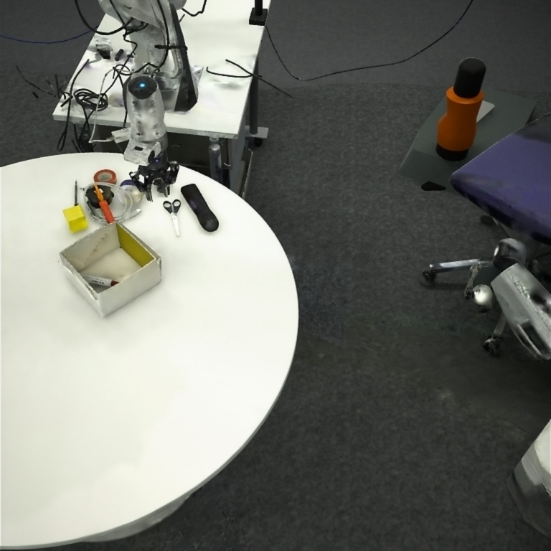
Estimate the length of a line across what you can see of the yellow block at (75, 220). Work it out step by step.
Physical size ≈ 6.7 cm
Opposite edges: (71, 207), (79, 230)
Apparent size = sqrt((79 - 71)^2 + (230 - 207)^2) = 24 px
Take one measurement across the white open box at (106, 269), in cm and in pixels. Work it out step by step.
Physical size ≈ 21.2 cm
Opposite edges: (76, 289), (146, 243)
Apparent size = sqrt((146 - 76)^2 + (289 - 243)^2) = 84 px
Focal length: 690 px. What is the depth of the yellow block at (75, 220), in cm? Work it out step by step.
Depth = focal length * physical size / apparent size = 690 * 6.7 / 24 = 192.6 cm
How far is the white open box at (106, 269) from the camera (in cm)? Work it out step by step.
Depth = focal length * physical size / apparent size = 690 * 21.2 / 84 = 174.1 cm
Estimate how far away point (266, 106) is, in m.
3.463
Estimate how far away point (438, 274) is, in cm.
277.7
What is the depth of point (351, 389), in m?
2.440
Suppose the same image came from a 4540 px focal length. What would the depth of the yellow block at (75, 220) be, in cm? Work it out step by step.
Depth = focal length * physical size / apparent size = 4540 * 6.7 / 24 = 1267.4 cm
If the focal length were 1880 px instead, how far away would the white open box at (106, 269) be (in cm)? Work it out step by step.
Depth = focal length * physical size / apparent size = 1880 * 21.2 / 84 = 474.5 cm
